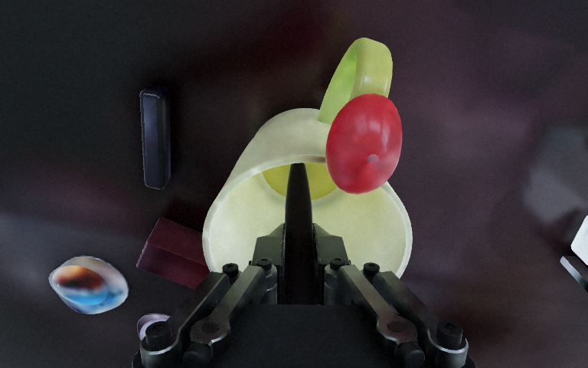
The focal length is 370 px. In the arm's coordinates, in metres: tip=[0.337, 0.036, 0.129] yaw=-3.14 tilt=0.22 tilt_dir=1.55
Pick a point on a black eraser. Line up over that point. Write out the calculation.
Black eraser: at (158, 164)
Going straight down, the gripper lands at: (298, 185)
Gap right in the picture ≈ -0.088 m
Gap up in the picture ≈ 0.023 m
Picture right, in the arm's axes = (cos(yaw), sin(yaw)) = (cos(-3.14), sin(-3.14)) = (-1.000, -0.002)
Picture up, in the arm's axes = (-sin(yaw), cos(yaw)) = (0.002, -1.000)
Move = gap right * picture right + gap up * picture up = -0.088 * (-1.000, -0.002) + 0.023 * (0.002, -1.000) = (0.088, -0.023) m
Goal = tip + move = (0.337, 0.036) + (0.088, -0.023) = (0.425, 0.013) m
Length of the move = sqrt(0.088^2 + (-0.023)^2) = 0.091 m
Already lined up (within 0.02 m)? 0.091 >= 0.02, so no
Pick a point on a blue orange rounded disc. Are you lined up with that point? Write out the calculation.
Blue orange rounded disc: at (93, 274)
Going straight down, the gripper lands at: (298, 185)
Gap right in the picture ≈ -0.165 m
Gap up in the picture ≈ -0.086 m
Picture right, in the arm's axes = (cos(yaw), sin(yaw)) = (cos(-3.14), sin(-3.14)) = (-1.000, -0.002)
Picture up, in the arm's axes = (-sin(yaw), cos(yaw)) = (0.002, -1.000)
Move = gap right * picture right + gap up * picture up = -0.165 * (-1.000, -0.002) + (-0.086) * (0.002, -1.000) = (0.165, 0.086) m
Goal = tip + move = (0.337, 0.036) + (0.165, 0.086) = (0.502, 0.122) m
Length of the move = sqrt(0.165^2 + 0.086^2) = 0.186 m
Lined up (within 0.02 m)? 0.186 >= 0.02, so no
